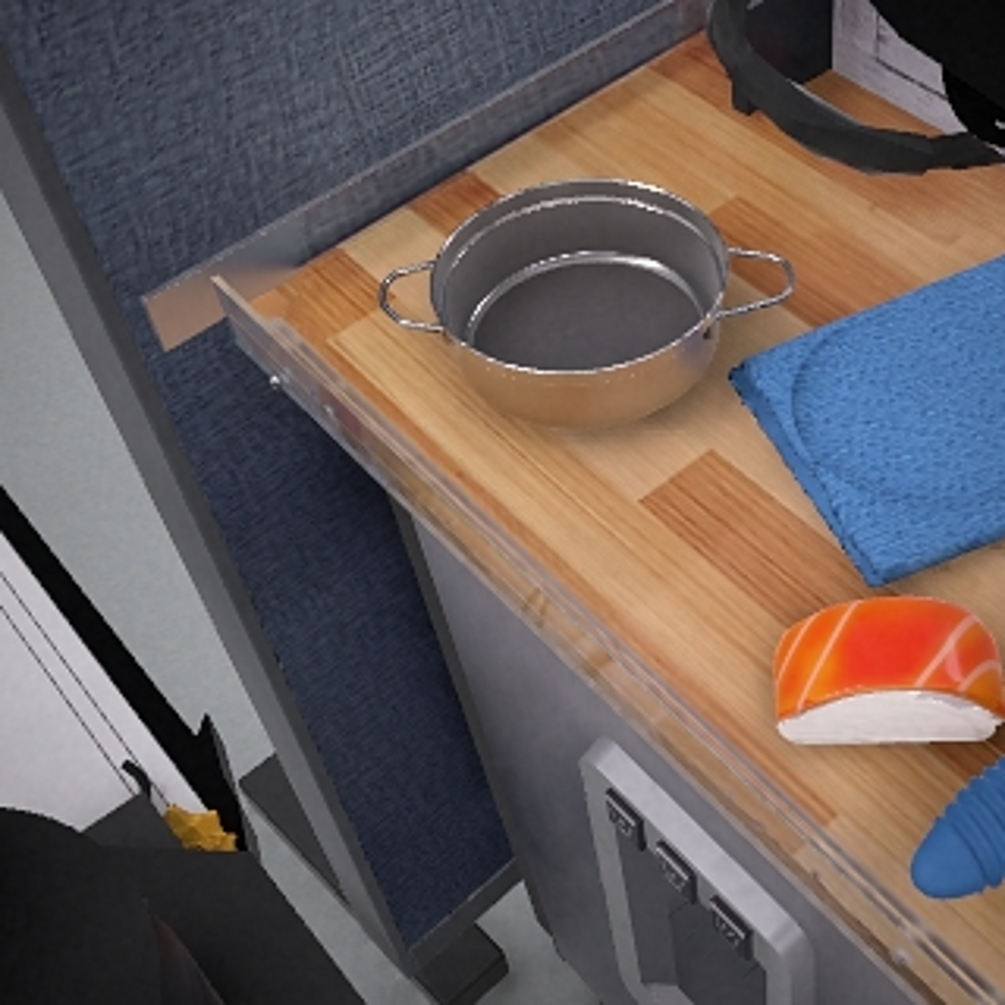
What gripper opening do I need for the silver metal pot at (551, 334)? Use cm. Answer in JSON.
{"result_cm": 10.2}
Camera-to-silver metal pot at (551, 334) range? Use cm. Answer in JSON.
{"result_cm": 51.2}
